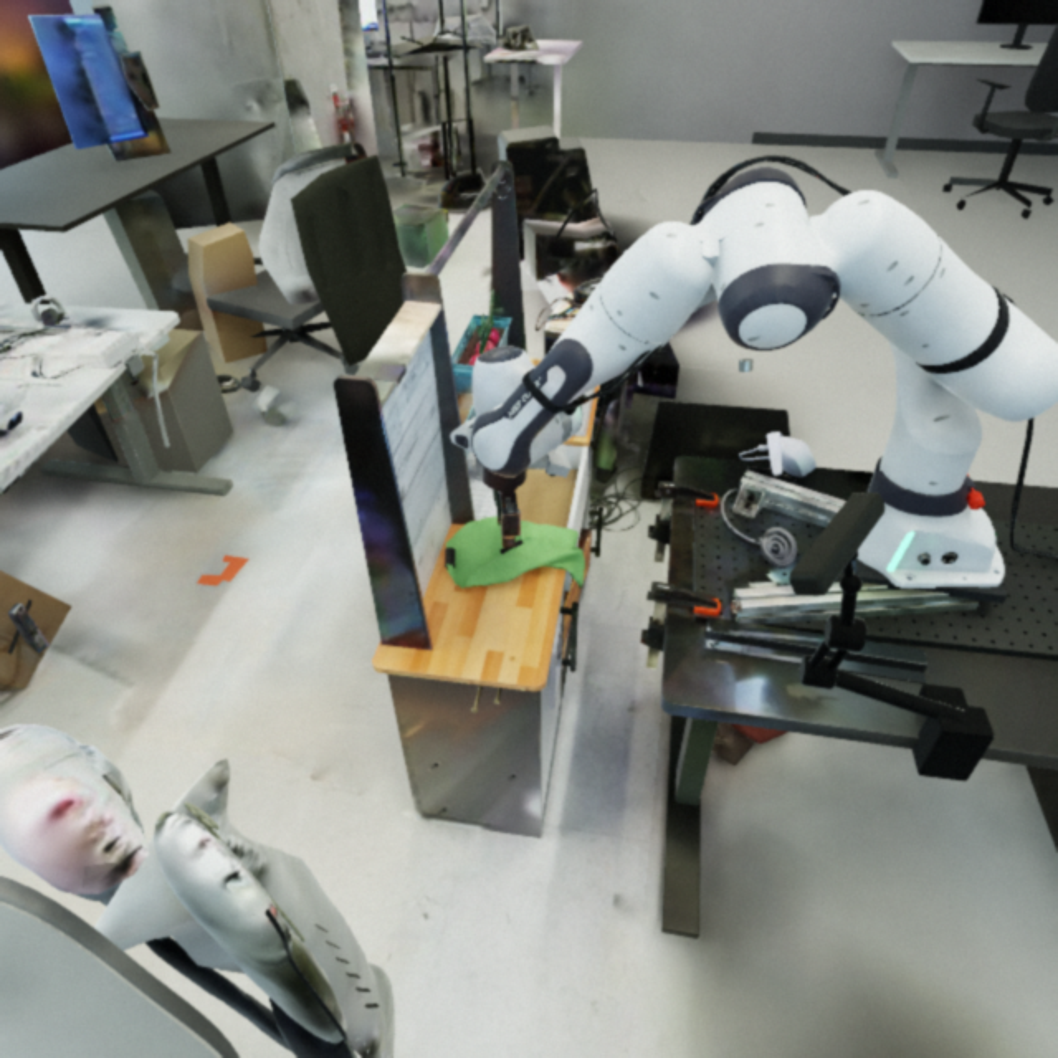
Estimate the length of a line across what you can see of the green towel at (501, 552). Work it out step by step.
Physical size ≈ 26.4 cm
Opposite edges: (445, 552), (583, 552)
Size in pixels = 583 − 445 = 138 px
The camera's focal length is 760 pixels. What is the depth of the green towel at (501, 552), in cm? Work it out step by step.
Distance from the camera = focal length × physical size / size in pixels = 760 × 26.4 / 138 = 145.4 cm
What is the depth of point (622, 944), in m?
1.45
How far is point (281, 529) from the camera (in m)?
2.42
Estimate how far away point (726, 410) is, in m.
2.76
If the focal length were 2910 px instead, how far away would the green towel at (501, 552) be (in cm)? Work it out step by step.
Distance from the camera = focal length × physical size / size in pixels = 2910 × 26.4 / 138 = 556.7 cm
